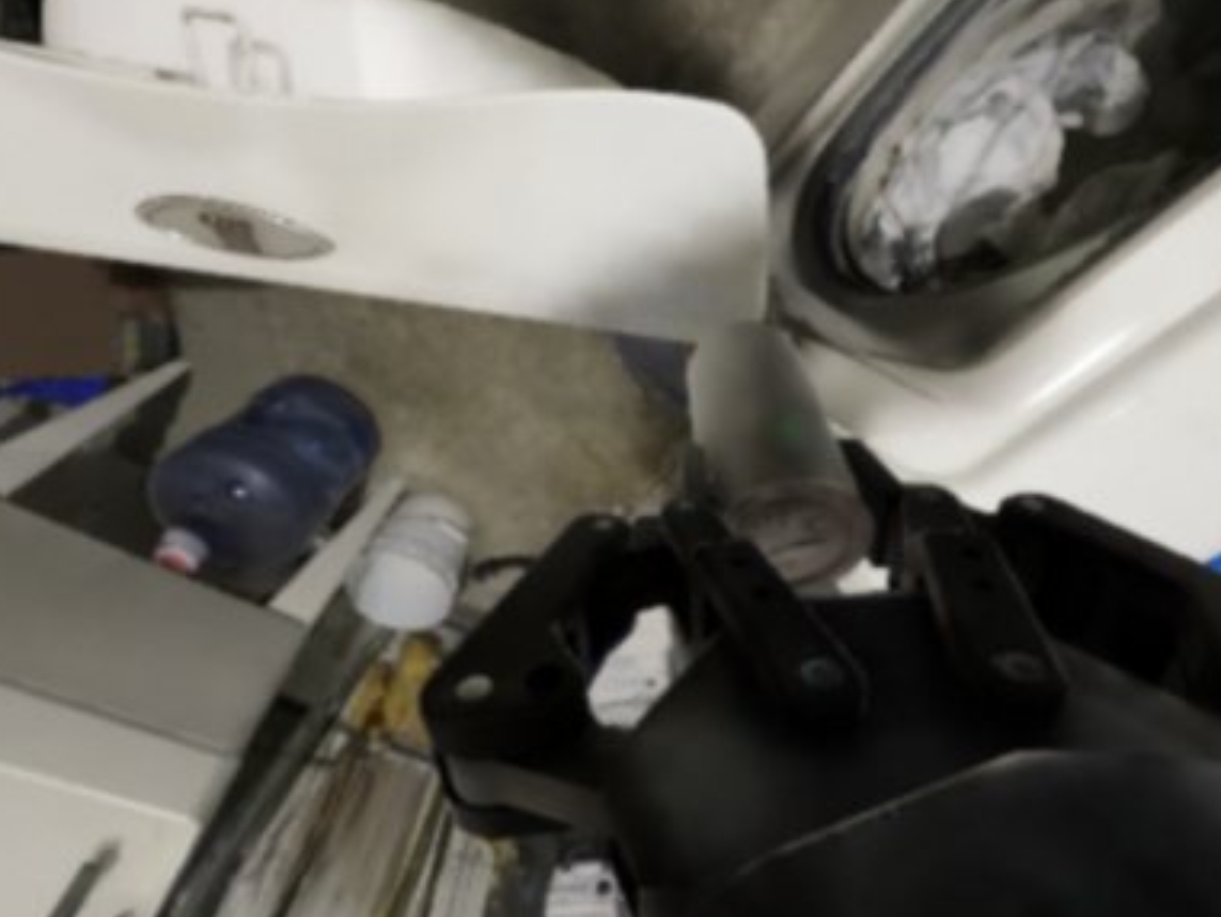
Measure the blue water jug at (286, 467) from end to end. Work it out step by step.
True span ~ 49.3 cm
Edges: (154, 559), (369, 410)
Span in pixels = sqrt((369 - 154)**2 + (559 - 410)**2) = 262 px
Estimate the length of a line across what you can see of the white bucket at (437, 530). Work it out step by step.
True span ~ 33.5 cm
Edges: (378, 623), (458, 503)
Span in pixels = sqrt((458 - 378)**2 + (623 - 503)**2) = 144 px
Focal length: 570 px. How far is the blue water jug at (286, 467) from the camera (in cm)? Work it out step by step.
Distance = focal length * true span / span in pixels = 570 * 49.3 / 262 = 107.3 cm
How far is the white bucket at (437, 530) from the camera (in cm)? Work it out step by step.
Distance = focal length * true span / span in pixels = 570 * 33.5 / 144 = 132.6 cm
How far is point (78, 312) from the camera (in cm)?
108.3
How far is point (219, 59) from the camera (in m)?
0.298
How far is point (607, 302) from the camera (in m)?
0.318
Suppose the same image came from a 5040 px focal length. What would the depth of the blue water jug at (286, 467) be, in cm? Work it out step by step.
Distance = focal length * true span / span in pixels = 5040 * 49.3 / 262 = 948.4 cm
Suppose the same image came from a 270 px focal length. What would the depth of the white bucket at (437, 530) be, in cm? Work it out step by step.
Distance = focal length * true span / span in pixels = 270 * 33.5 / 144 = 62.8 cm
